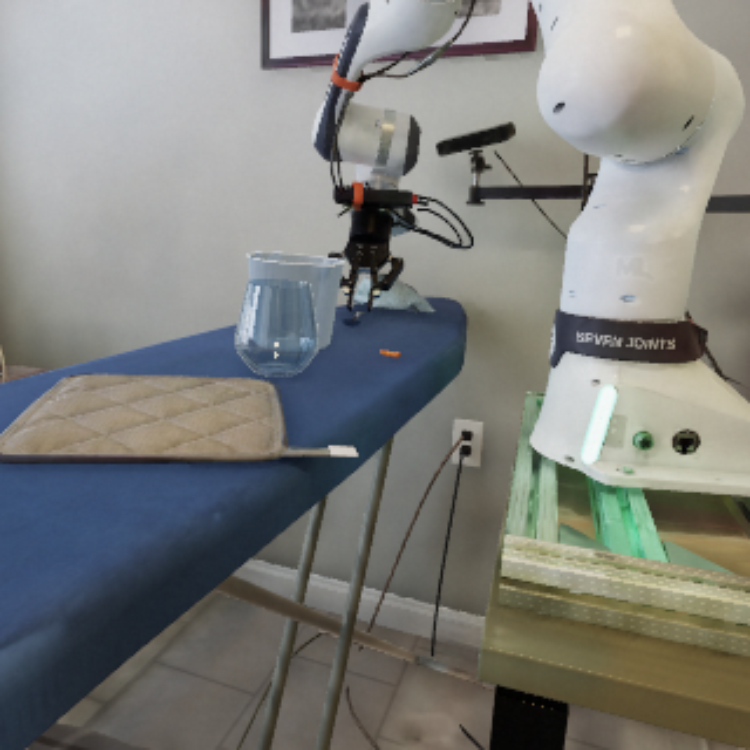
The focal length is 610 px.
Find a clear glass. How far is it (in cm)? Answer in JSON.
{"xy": [266, 331], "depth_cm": 63.2}
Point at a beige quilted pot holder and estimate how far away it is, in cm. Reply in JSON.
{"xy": [169, 411], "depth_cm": 51.6}
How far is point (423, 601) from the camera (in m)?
1.626
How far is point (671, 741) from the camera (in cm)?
131.5
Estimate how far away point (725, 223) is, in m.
1.198
